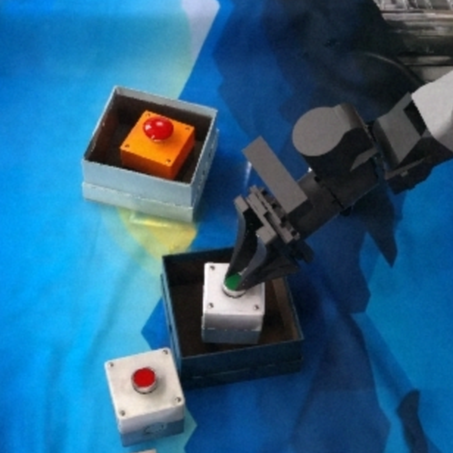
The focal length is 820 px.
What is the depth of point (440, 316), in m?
1.092
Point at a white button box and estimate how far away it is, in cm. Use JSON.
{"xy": [231, 319], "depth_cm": 95.0}
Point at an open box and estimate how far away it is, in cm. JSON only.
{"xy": [122, 121], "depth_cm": 118.3}
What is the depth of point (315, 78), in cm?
129.2
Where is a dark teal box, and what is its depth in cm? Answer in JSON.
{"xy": [206, 378], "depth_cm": 96.6}
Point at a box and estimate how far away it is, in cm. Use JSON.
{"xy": [188, 213], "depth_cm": 109.7}
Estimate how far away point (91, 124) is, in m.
1.182
